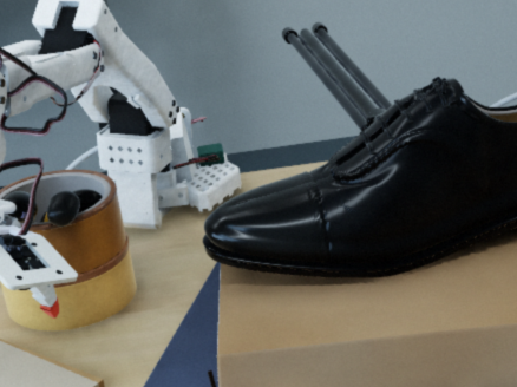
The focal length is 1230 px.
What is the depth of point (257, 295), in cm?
74.4
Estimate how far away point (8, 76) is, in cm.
73.0
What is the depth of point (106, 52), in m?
0.85
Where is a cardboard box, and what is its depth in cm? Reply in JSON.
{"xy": [495, 299], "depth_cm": 69.4}
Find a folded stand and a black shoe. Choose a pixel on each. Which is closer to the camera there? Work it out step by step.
Folded stand: at (358, 110), depth: about 109.7 cm
Black shoe: at (326, 217), depth: about 72.6 cm
Depths: 72.6 < 109.7
Closer: black shoe
